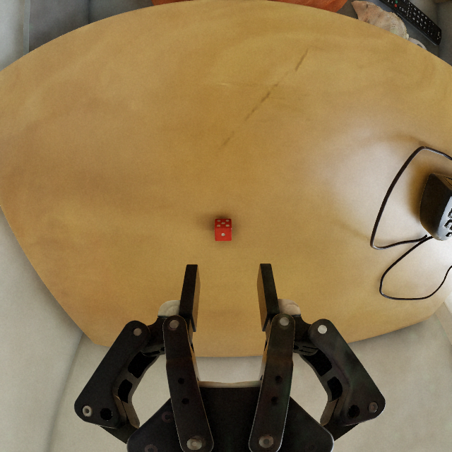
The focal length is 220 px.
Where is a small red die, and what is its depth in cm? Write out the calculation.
Pixel: (225, 235)
Endpoints: (222, 218), (222, 240)
Apparent size = 240 - 218 = 22 px
Actual size ~ 1.9 cm
Depth = focal length * actual size / apparent size = 220 * 1.9 / 22 = 19.0 cm
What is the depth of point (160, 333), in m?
0.10
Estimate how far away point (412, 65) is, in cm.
10.5
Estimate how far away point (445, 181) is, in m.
0.14
